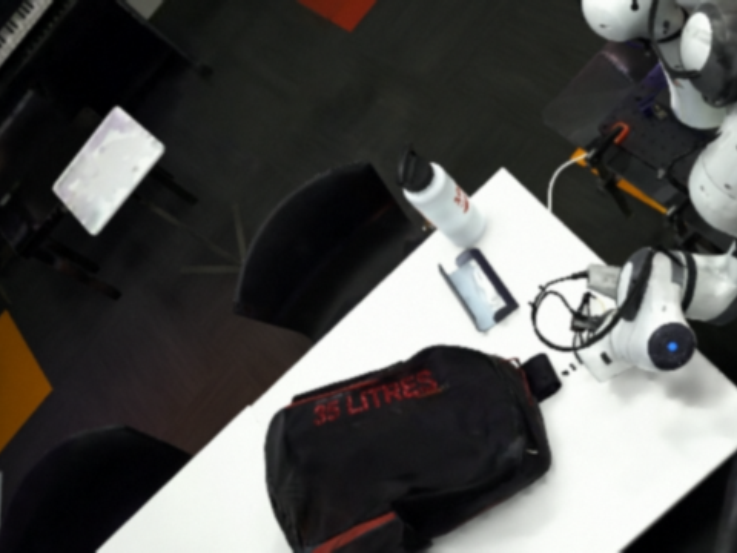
Of the white water bottle @ [450, 197] and pixel [415, 40], the shallower in depth is the white water bottle @ [450, 197].
A straight line from the glasses case @ [467, 294] to pixel [541, 29] would be 152 centimetres long.
The distance between the lens and the glasses case @ [467, 294] is 180 centimetres.
Taking pixel [294, 535] as the reference, pixel [407, 76] is farther away by 162 centimetres.
Straight-line distance, the white water bottle @ [450, 197] to pixel [294, 535]: 70 centimetres.
